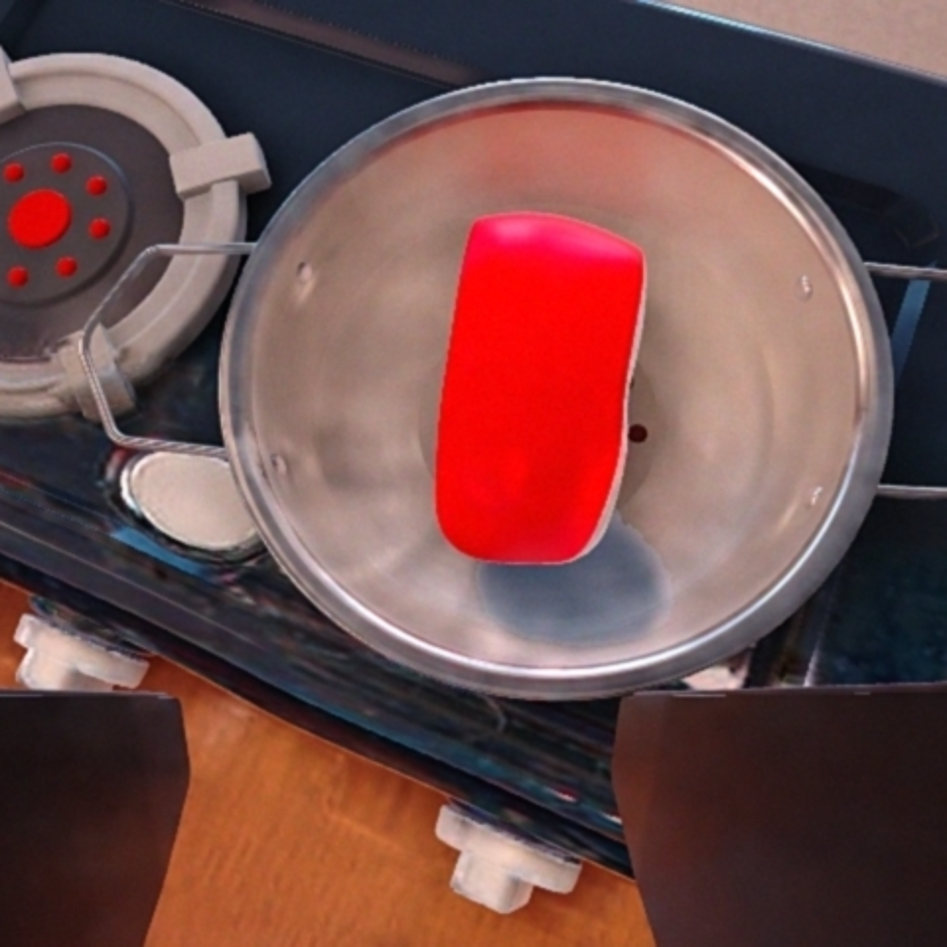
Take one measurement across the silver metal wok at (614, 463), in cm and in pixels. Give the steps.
True size ≈ 9.9 cm
Endpoints: (418, 104), (722, 660)
Size in the image = sqrt((722 - 418)^2 + (660 - 104)^2) = 634 px
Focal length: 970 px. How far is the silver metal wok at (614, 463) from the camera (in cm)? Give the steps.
Distance = focal length * true size / size in the image = 970 * 9.9 / 634 = 15.1 cm
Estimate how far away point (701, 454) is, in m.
0.166
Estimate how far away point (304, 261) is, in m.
0.162
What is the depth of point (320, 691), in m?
0.167
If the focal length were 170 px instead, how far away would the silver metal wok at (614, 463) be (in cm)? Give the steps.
Distance = focal length * true size / size in the image = 170 * 9.9 / 634 = 2.7 cm
